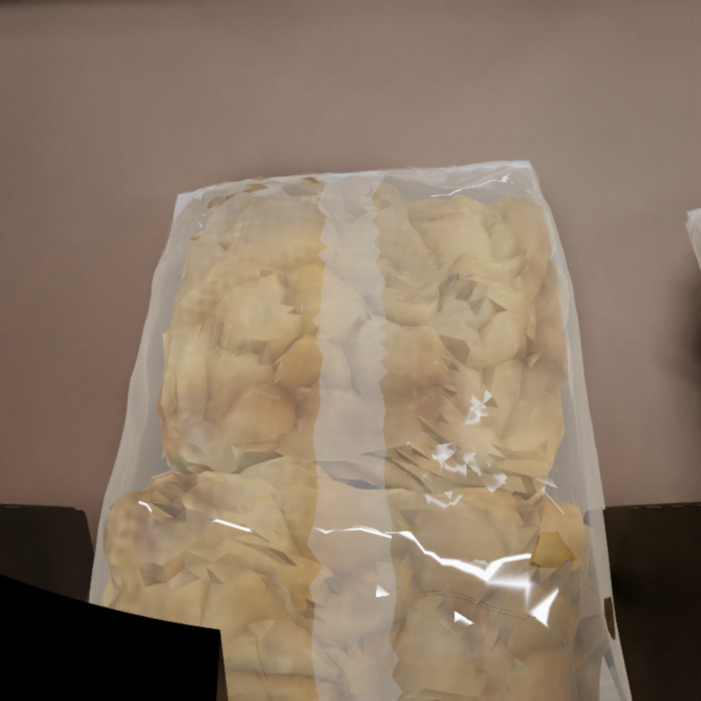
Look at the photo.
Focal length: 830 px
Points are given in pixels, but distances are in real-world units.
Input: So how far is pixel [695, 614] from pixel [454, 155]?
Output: About 10.2 cm
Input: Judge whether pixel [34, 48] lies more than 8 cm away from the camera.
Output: Yes
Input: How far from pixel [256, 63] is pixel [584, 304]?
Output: About 8.0 cm
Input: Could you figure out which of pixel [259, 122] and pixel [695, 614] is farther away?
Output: Pixel [259, 122]
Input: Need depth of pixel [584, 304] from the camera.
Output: About 15.6 cm
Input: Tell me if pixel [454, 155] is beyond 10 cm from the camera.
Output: Yes
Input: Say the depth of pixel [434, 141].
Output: About 16.2 cm
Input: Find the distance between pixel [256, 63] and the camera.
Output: About 16.4 cm
